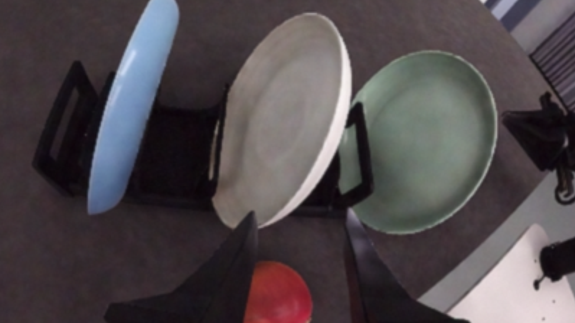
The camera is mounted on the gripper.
Side of the blue plate at [139, 90] with respect to the end effector: left or right?
left
How far the fingers are from the point at [539, 134]? I need it in centimeters.
31.8
In which direction and by how much should the end effector translate sideways to align with the point at [258, 157]? I need it in centimeters. Use signs: + is right.
-5.2
My fingers vs the point at [179, 263]: how far apart, left to right? I need it in centimeters. Use signs: + is right.
-13.2
Teleop check — nudging the hand 9 cm forward, would it still be short of the blue plate at [139, 90]? Answer yes or no.
No.
Tell me the along-axis distance from the gripper's tips to the point at [179, 263]. I need it in centimeters.
6.4
